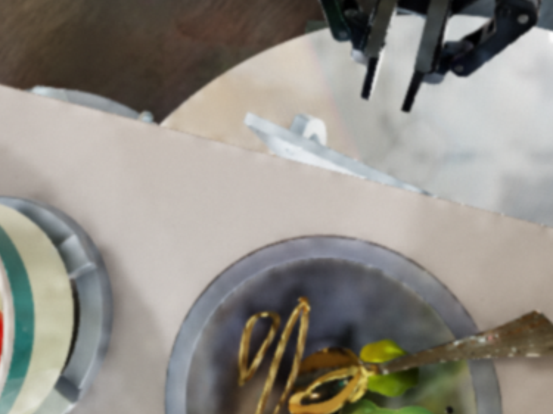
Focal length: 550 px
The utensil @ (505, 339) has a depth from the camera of 248 mm.
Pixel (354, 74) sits 744 mm from the camera.
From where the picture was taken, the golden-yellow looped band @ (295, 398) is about 317 mm away.
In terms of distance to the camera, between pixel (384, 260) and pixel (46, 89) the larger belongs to pixel (46, 89).
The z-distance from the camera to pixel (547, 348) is 238 mm.
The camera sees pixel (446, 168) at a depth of 714 mm.
